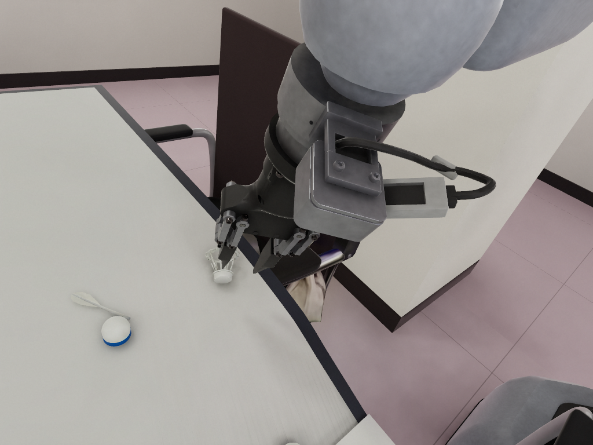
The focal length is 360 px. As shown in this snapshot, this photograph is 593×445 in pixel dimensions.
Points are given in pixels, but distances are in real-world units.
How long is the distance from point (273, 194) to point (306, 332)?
213 millimetres

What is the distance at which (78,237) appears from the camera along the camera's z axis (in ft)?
1.54

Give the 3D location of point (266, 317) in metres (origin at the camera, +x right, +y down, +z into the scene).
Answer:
(-0.035, 0.112, 0.428)

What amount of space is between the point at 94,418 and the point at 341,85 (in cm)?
33.7

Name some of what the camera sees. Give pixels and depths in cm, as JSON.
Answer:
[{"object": "white feather", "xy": [88, 298], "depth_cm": 40.1}]

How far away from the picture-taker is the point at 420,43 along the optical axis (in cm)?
14.9

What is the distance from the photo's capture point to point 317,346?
41.0cm

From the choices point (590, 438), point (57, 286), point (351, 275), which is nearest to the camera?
point (57, 286)

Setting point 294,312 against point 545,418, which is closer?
point 294,312

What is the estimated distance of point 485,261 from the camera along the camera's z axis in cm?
178.9

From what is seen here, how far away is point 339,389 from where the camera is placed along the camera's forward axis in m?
0.38

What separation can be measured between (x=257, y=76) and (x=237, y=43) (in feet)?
0.31

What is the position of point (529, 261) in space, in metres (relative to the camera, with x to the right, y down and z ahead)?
(1.188, 0.200, 1.851)

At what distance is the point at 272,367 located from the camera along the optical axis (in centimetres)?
38.0

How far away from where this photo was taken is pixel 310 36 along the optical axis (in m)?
0.17

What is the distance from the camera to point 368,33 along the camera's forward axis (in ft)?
0.49

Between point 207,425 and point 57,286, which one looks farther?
point 57,286

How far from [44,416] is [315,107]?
0.34 metres
